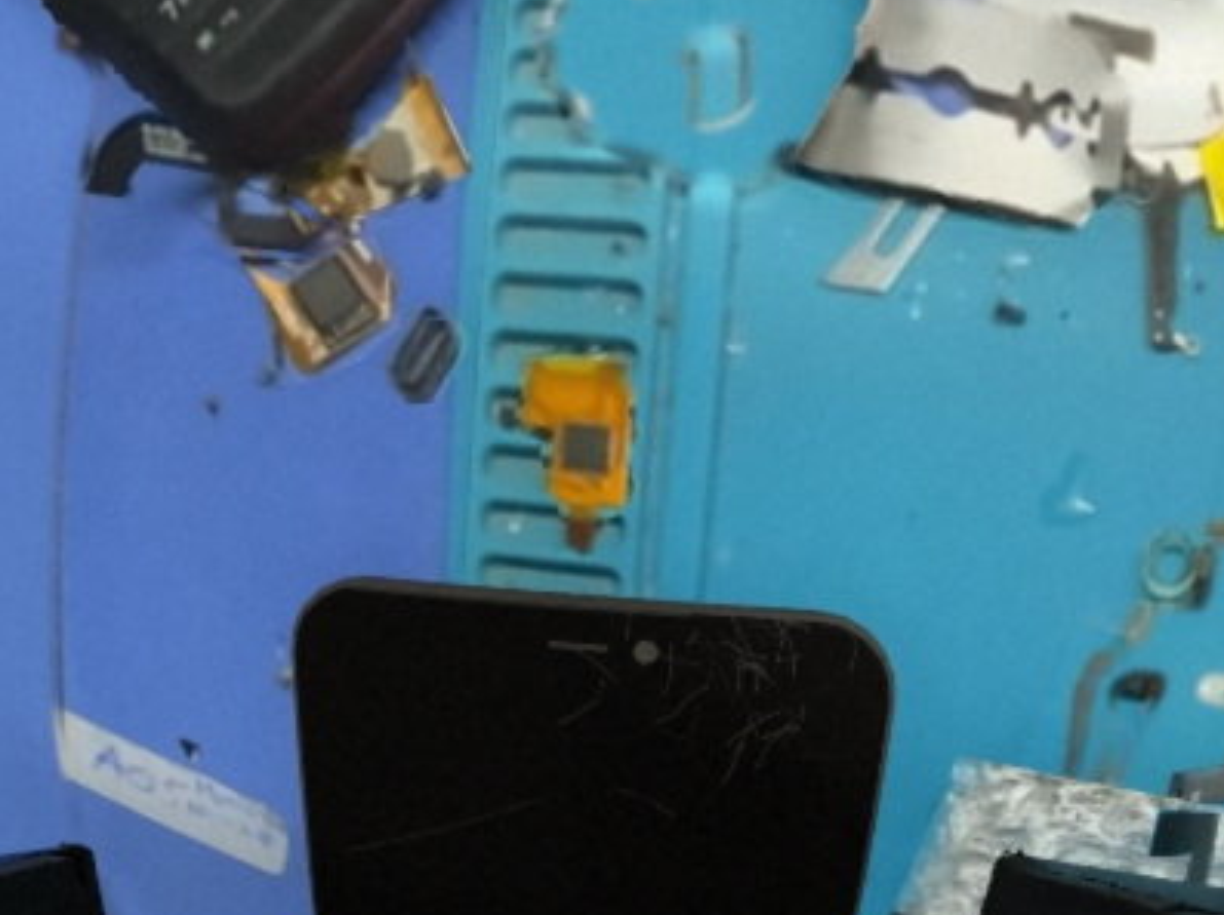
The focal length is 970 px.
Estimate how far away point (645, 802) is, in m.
0.109
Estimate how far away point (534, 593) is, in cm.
10.8
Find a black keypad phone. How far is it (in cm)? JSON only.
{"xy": [275, 50], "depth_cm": 9.3}
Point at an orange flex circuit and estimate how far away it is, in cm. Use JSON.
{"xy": [596, 445], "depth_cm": 10.4}
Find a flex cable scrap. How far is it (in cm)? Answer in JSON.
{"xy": [306, 294], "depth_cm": 10.9}
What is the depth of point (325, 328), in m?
0.109
